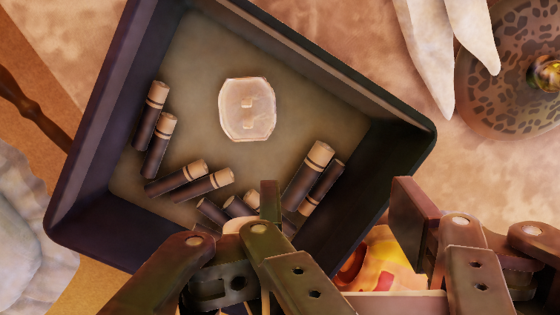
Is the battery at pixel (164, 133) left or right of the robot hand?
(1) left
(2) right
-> 1
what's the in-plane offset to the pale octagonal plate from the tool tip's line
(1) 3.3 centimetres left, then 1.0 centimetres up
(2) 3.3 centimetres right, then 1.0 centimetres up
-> 1
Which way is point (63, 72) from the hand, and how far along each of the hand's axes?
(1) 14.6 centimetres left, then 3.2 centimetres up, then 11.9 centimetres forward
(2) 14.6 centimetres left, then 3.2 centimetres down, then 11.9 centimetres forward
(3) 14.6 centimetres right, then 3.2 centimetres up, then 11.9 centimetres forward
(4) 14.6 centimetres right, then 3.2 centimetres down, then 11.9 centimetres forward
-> 1
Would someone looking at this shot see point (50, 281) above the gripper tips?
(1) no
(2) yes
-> 1
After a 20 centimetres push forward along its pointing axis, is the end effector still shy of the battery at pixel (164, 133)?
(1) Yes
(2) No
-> 2
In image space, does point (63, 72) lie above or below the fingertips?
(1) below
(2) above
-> 2
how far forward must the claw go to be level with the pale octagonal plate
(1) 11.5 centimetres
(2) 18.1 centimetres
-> 1
